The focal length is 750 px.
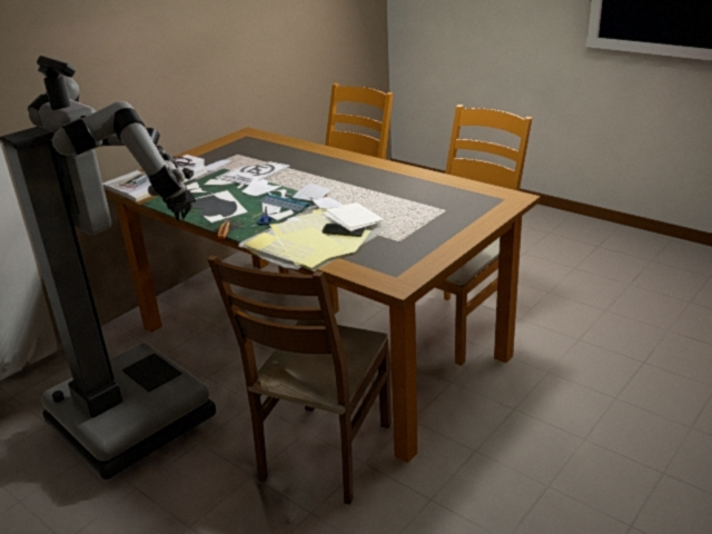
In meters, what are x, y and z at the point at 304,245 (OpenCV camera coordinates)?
(-0.178, -0.075, 2.565)

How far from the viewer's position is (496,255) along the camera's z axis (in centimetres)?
312.9

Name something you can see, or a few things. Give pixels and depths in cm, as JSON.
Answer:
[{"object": "green cutting mat", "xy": [253, 204], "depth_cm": 291.6}, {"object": "white printed sign", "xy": [268, 169], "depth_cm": 321.8}, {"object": "sticker sheet", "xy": [295, 248], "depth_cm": 254.5}, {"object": "yellow sticker sheets", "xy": [293, 225], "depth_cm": 270.5}, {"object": "wooden chair", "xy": [329, 378], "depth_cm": 244.8}]

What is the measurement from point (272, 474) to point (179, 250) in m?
1.547

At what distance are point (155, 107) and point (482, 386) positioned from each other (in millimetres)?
1943

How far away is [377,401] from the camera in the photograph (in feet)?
9.779

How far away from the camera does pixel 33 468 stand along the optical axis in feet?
9.005

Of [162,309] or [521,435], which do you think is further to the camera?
[162,309]

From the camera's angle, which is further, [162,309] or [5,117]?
[162,309]

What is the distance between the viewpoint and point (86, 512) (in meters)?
2.548

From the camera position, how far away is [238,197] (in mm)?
2980

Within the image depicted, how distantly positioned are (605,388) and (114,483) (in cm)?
190.4

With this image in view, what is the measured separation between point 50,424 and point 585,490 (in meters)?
1.971

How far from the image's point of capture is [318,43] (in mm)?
4216

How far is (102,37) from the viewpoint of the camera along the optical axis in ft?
10.371

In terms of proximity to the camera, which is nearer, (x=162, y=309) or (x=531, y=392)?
(x=531, y=392)

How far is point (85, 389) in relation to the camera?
104.81 inches

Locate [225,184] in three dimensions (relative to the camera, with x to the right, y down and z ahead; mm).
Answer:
(-542, -344, 3098)
